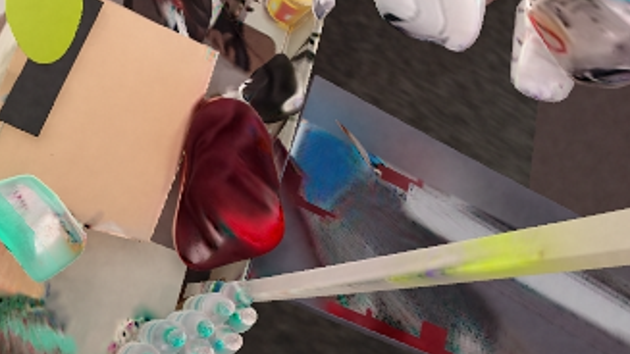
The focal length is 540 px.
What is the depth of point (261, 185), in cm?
112.6
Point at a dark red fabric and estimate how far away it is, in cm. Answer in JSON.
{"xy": [218, 214], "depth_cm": 108.6}
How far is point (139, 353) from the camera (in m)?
0.953
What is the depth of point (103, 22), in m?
1.156
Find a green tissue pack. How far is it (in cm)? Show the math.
Position in the image: (0, 202)
Edges: (2, 242), (57, 194)
Apparent size = sqrt((57 - 2)^2 + (242 - 194)^2) = 73 px
True size: about 11.9 cm
Distance from the camera = focal length * true size / apparent size = 540 * 11.9 / 73 = 88.0 cm
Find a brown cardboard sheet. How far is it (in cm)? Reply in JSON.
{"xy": [126, 147], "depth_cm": 111.4}
